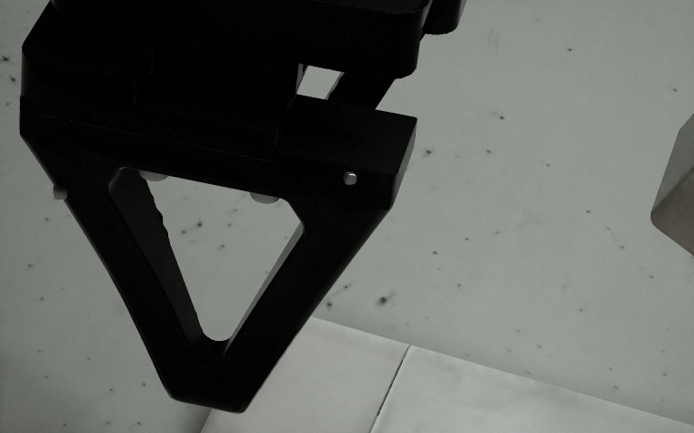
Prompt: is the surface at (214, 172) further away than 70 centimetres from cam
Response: no

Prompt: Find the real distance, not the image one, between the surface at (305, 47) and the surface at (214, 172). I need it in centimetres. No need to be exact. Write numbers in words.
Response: three centimetres

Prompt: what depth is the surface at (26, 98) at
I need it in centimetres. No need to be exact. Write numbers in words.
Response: forty-two centimetres

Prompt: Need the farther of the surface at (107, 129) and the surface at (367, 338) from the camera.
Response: the surface at (367, 338)

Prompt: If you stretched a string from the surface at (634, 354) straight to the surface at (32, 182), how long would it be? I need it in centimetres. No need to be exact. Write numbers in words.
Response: sixteen centimetres

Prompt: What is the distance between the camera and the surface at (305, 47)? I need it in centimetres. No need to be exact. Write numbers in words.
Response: forty-one centimetres

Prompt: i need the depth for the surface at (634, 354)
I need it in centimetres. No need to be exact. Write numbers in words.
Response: fifty-nine centimetres

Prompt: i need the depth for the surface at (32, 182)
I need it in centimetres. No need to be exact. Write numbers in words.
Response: sixty-three centimetres

